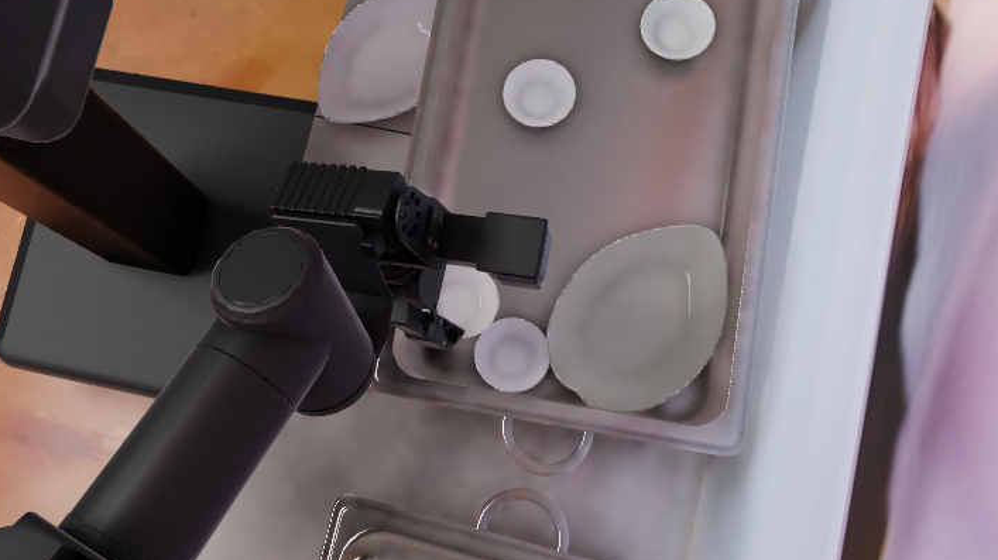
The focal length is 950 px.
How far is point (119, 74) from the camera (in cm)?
175.0
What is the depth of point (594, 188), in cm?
93.8
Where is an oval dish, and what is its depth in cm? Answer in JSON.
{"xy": [672, 295], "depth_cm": 90.4}
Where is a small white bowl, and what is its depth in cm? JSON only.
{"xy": [676, 11], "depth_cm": 95.3}
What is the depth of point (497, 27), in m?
0.984
